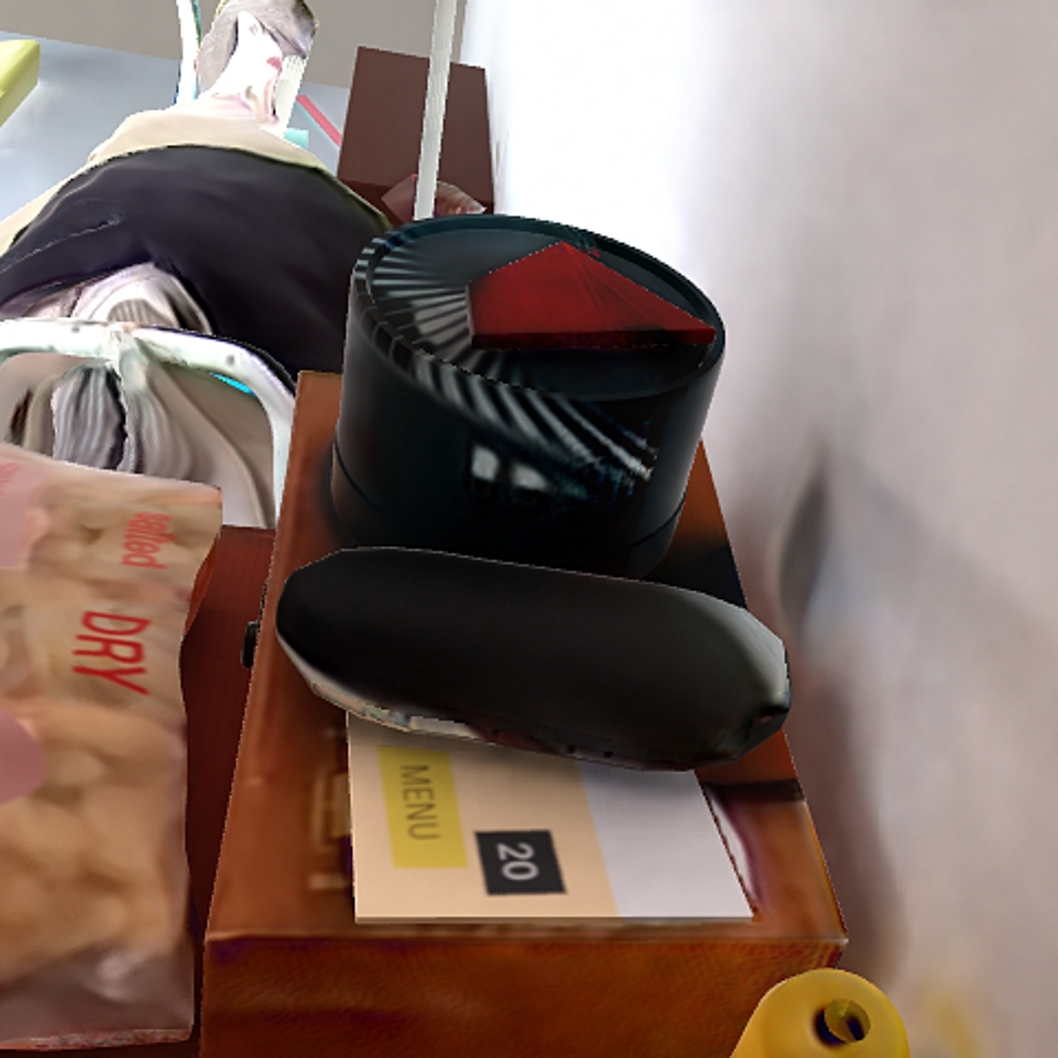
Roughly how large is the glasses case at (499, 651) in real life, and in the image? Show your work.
Actual size ≈ 14.5 cm
Opposite edges: (275, 615), (791, 700)
Size in pixels = √((791 − 275)² + (700 − 615)²) = 523 px
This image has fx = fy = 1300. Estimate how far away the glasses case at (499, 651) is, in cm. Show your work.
Distance from the camera = focal length × actual size / size in pixels = 1300 × 14.5 / 523 = 36.0 cm
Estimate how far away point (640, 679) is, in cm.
35.6
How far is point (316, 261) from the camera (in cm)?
85.9
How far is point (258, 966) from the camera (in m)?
0.323
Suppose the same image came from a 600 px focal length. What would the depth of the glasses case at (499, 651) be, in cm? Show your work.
Distance from the camera = focal length × actual size / size in pixels = 600 × 14.5 / 523 = 16.6 cm
